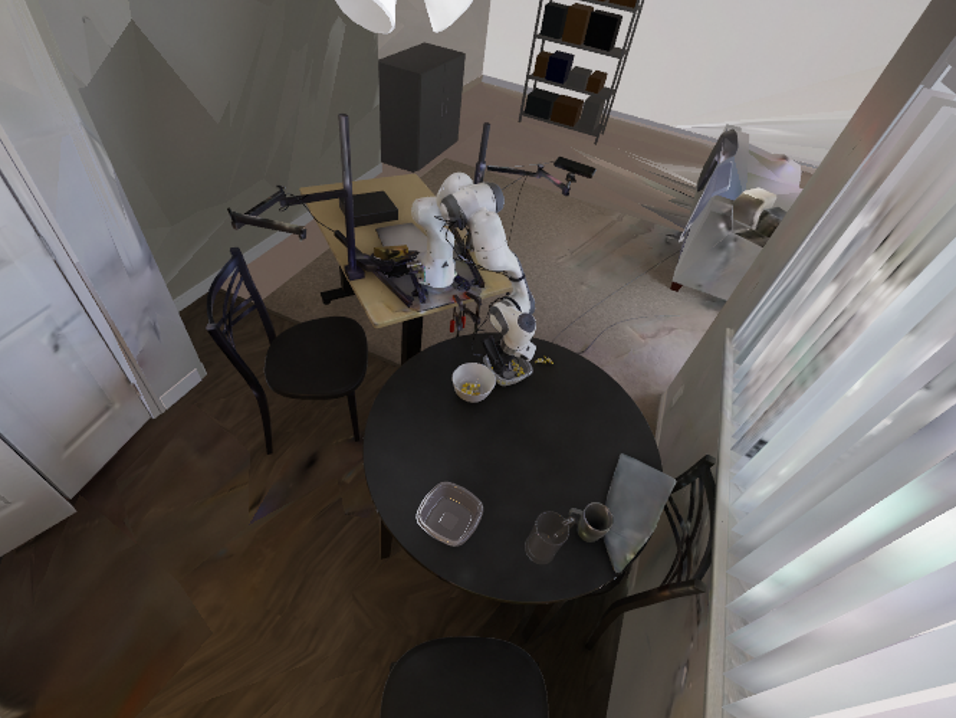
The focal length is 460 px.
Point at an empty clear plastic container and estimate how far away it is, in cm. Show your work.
Pixel: (447, 518)
Endpoints: (422, 499), (477, 526)
Apparent size = √((477 − 422)² + (526 − 499)²) = 61 px
Physical size ≈ 18.0 cm
Distance = focal length × physical size ÷ apparent size = 460 × 18.0 ÷ 61 = 135.7 cm
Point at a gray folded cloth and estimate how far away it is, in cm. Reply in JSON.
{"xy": [650, 492], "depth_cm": 155.6}
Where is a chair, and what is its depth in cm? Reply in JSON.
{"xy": [450, 701], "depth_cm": 133.5}
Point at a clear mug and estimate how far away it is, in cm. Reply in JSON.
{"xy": [536, 548], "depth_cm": 130.8}
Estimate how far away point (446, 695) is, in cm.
134.3
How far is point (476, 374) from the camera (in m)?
1.80
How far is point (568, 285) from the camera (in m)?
3.58
